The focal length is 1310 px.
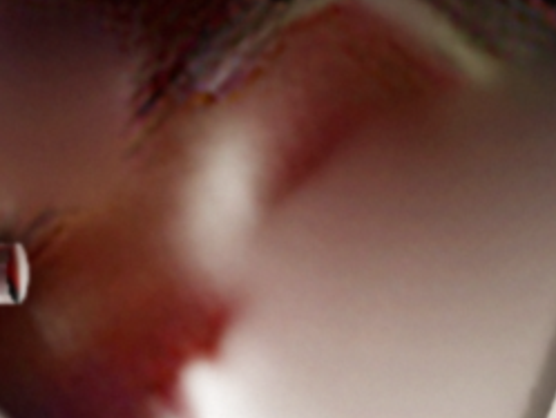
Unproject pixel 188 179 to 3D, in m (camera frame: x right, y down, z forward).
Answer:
(-0.015, -0.005, 0.213)

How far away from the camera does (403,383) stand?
0.706ft

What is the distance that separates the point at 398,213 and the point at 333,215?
1.0 cm

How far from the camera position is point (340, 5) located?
0.205 meters

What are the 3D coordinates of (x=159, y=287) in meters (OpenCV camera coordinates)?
(-0.020, 0.013, 0.217)

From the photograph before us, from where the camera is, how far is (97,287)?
0.718ft

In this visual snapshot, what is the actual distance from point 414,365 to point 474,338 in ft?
0.035

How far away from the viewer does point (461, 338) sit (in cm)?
21.3

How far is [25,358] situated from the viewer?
0.223 m

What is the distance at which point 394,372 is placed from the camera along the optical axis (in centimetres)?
21.5

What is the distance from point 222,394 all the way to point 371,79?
58 millimetres

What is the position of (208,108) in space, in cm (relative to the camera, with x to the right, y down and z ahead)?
(-1.1, -1.6, 21.1)

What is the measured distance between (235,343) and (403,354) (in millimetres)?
28

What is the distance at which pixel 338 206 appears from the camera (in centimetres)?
21.1

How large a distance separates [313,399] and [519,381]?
0.033m

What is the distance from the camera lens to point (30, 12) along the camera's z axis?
21.2 cm

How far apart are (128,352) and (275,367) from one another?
0.99 inches

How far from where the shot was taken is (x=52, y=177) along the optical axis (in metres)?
0.216
